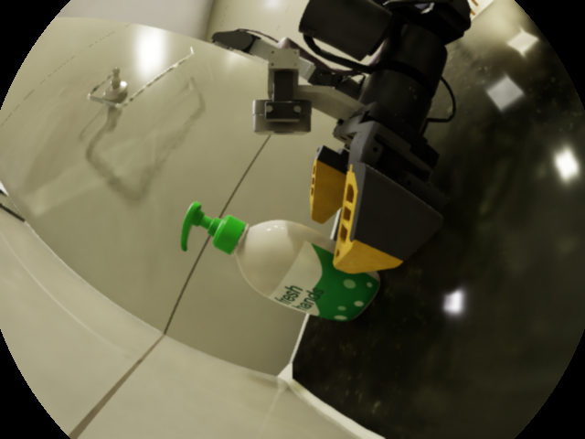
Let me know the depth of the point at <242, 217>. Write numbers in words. Two hundred eighty-two millimetres
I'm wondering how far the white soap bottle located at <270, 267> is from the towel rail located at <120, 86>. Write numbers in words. Four hundred sixteen millimetres
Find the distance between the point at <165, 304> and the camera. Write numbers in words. Two hundred seven millimetres
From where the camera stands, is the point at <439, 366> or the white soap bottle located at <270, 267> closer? The point at <439, 366>
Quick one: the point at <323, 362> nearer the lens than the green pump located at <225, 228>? No
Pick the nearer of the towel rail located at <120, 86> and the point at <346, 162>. The point at <346, 162>
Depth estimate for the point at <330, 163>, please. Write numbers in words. Two hundred six millimetres
